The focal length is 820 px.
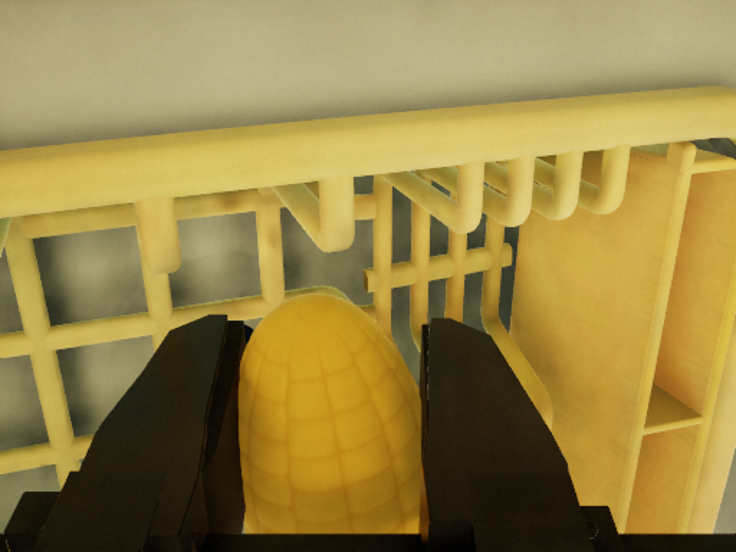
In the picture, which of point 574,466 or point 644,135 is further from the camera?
point 574,466

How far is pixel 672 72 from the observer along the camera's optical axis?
0.13m

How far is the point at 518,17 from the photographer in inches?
4.78

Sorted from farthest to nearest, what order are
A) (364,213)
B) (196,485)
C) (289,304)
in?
(364,213)
(289,304)
(196,485)

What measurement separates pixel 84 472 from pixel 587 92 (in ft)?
0.30

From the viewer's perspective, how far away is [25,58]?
0.341 feet

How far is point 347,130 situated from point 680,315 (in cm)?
8.4

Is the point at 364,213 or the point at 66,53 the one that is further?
the point at 364,213

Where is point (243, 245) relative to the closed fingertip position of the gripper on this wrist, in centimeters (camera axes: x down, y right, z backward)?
(-2.3, -2.2, -4.9)

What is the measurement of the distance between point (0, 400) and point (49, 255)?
3.6 centimetres

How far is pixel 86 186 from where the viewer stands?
10.5 centimetres

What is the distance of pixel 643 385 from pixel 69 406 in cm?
12.4

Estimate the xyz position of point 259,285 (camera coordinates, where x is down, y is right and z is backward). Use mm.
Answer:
(2, -25, -189)

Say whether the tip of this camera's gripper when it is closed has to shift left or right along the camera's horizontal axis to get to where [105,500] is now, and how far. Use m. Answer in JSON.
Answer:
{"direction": "left", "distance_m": 0.024}

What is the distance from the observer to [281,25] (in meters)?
0.11

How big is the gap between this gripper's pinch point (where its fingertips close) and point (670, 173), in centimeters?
6.4

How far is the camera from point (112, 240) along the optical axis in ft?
0.57

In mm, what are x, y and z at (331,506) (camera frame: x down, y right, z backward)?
(32, -5, -115)

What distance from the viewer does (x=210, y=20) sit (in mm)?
109

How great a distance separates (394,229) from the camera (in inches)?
7.55

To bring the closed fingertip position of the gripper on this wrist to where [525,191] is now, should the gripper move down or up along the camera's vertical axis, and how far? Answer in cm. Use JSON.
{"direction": "up", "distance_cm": 2.9}

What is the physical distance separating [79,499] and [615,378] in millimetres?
105

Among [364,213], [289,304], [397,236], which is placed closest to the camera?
[289,304]

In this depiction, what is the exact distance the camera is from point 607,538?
9.6cm

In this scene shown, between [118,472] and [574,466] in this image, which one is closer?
[118,472]

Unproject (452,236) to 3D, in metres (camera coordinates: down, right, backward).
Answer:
(-0.008, 0.018, -0.174)

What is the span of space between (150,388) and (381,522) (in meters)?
0.04
